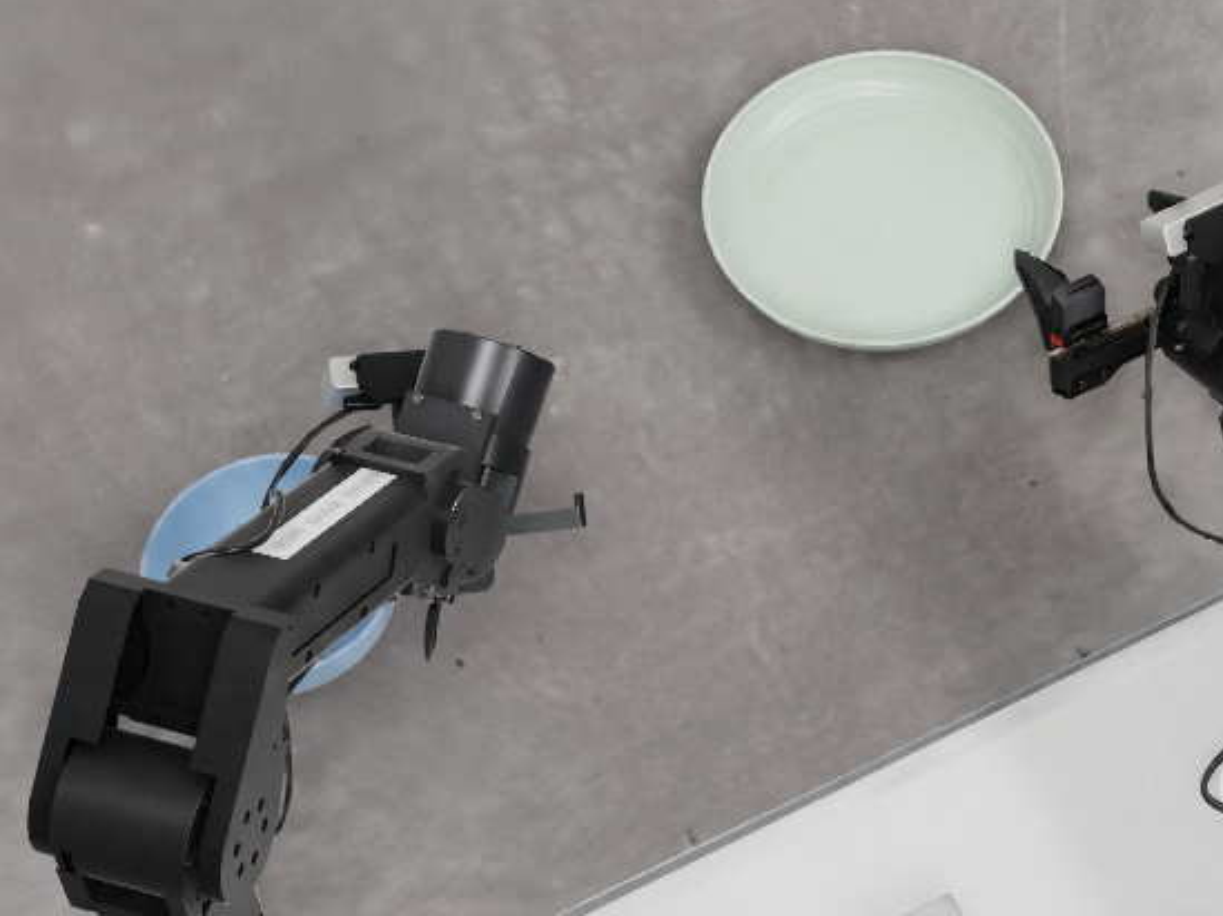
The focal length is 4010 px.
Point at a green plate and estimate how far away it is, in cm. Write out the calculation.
Position in the image: (861, 212)
Edges: (702, 200), (1062, 200)
Size in pixels = 1062 - 702 = 360 px
True size ≈ 20.0 cm
Distance = focal length × true size / size in pixels = 4010 × 20.0 / 360 = 222.8 cm
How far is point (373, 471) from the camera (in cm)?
178.7
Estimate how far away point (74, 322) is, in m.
2.217
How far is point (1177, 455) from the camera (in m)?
2.142
